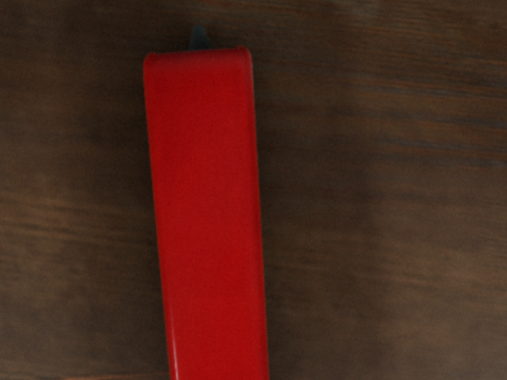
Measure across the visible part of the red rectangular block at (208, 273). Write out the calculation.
True size: about 2.1 cm
Edge pixels: (161, 276), (263, 270)
Size in pixels = sqrt((263 - 161)^2 + (276 - 270)^2) = 102 px
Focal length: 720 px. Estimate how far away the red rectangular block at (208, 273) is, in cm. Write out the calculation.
Distance = focal length * true size / size in pixels = 720 * 2.1 / 102 = 14.8 cm
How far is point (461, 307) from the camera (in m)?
0.188
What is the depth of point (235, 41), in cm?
18.1
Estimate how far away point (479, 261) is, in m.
0.187
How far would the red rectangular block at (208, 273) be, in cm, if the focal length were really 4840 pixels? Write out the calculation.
Distance = focal length * true size / size in pixels = 4840 * 2.1 / 102 = 99.6 cm
